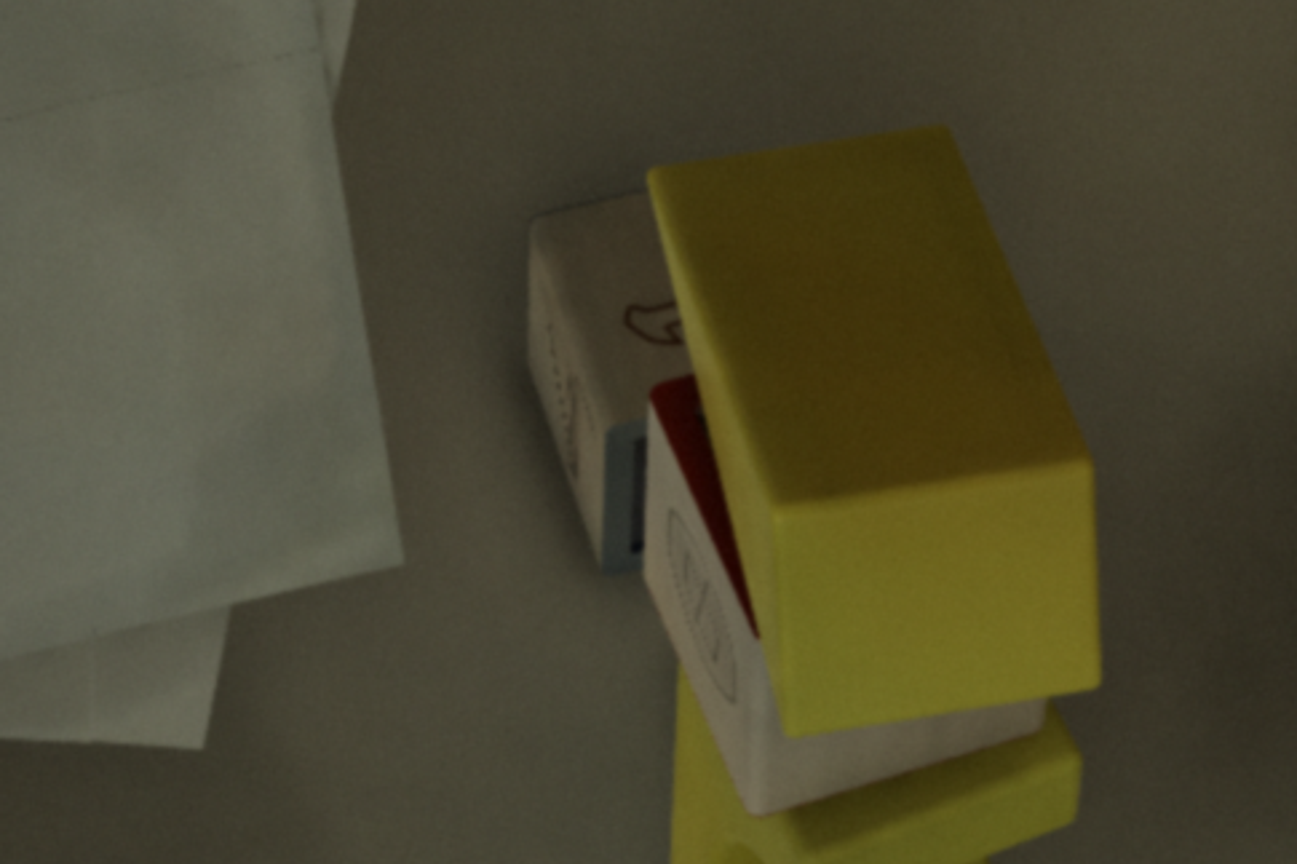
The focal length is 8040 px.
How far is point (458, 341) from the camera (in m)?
0.923
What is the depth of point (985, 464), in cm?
70.6
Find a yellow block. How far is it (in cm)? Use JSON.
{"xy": [915, 367], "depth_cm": 72.0}
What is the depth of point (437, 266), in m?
0.929
